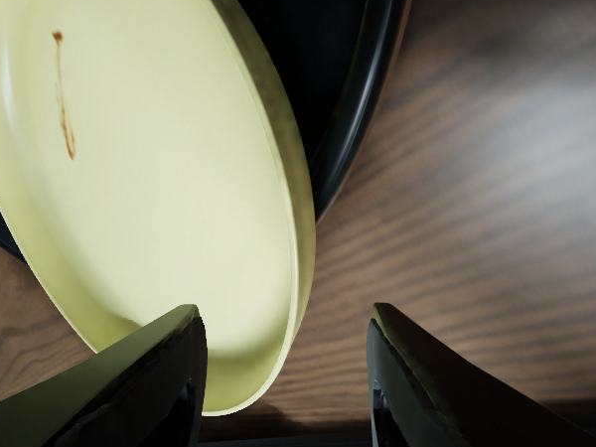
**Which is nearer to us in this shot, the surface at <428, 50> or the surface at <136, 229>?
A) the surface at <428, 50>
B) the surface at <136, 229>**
A)

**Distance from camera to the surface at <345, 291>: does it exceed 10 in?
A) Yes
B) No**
B)

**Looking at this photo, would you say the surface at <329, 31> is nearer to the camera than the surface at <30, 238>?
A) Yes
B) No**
A)

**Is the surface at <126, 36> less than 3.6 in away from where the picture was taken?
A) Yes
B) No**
B)

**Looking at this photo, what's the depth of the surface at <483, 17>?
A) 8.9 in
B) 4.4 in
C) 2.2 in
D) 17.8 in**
B)

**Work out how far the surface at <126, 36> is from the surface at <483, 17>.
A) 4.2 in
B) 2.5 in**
A)

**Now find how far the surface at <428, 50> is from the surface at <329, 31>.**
1.1 in

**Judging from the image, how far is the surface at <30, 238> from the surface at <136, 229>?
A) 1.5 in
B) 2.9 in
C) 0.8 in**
B)

